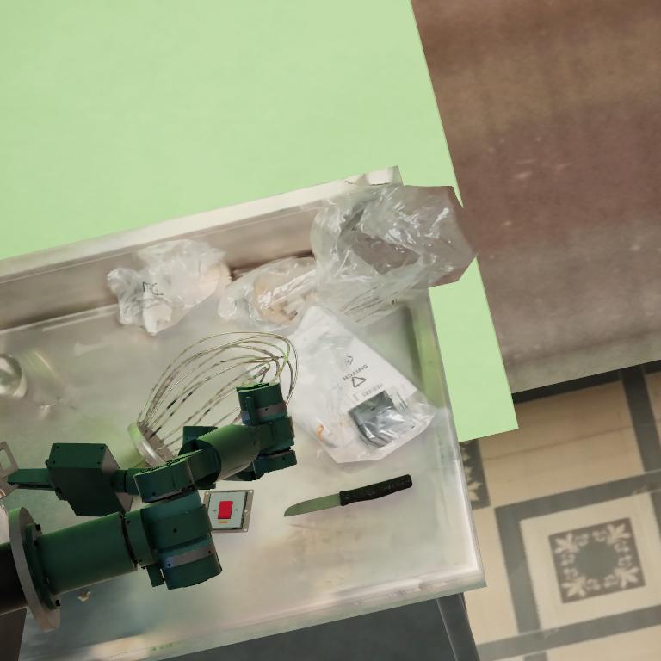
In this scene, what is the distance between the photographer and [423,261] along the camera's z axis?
4451mm

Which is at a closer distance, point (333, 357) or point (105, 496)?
point (105, 496)

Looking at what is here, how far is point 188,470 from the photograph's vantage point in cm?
348.4

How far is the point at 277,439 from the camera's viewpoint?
3773 millimetres

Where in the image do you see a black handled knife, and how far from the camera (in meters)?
(401, 480), 4.249 meters

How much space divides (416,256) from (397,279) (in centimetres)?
5.1

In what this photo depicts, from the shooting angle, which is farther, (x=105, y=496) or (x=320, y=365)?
(x=320, y=365)

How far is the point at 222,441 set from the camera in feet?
11.846

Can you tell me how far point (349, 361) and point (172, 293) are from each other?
1.138 ft

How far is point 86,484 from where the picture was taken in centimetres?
406.9

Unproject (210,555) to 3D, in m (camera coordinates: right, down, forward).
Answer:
(-0.157, 0.294, 3.476)

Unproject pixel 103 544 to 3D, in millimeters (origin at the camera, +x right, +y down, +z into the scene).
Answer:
(-295, 278, 3459)

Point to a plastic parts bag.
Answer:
(342,373)

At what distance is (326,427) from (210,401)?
199 millimetres

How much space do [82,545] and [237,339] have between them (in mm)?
925

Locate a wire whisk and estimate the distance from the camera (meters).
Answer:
(138, 435), 4.286 meters

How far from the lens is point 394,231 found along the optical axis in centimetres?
442.1

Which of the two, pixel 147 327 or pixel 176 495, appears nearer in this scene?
pixel 176 495

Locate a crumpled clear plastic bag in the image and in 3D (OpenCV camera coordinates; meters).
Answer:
(413, 236), at (0.138, -0.157, 4.428)

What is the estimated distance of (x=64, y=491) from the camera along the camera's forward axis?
13.457 ft

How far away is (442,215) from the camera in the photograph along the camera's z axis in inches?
175.11
